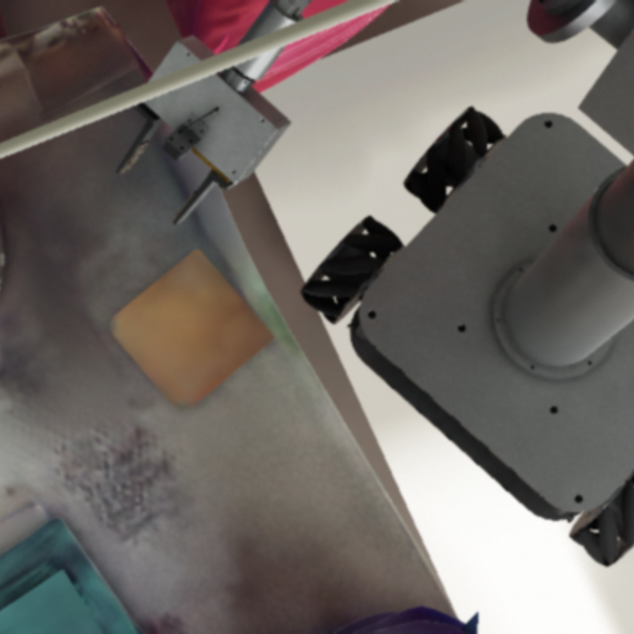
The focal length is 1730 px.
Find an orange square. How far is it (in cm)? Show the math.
Location: (163, 338)
Opposite edges: (151, 284), (228, 377)
Size in the image = sqrt((228 - 151)^2 + (377 - 284)^2) = 121 px
Physical size ≈ 15.5 cm
Depth = focal length * physical size / size in the image = 1730 * 15.5 / 121 = 221.6 cm
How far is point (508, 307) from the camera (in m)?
2.64
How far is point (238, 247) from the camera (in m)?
2.23
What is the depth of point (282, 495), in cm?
216.6
